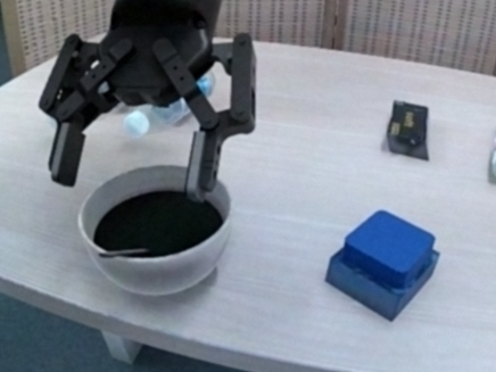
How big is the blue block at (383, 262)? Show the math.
Physical size ~ 7.6 cm
Edge pixels: (358, 302), (409, 222)
Size in the image = sqrt((409 - 358)**2 + (302 - 222)**2) = 95 px
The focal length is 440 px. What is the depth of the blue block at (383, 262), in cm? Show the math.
Depth = focal length * physical size / size in the image = 440 * 7.6 / 95 = 35.2 cm
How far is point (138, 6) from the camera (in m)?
0.253
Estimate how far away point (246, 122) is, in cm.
25.4
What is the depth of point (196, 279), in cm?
30.0
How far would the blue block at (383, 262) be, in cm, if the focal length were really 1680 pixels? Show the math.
Depth = focal length * physical size / size in the image = 1680 * 7.6 / 95 = 134.4 cm
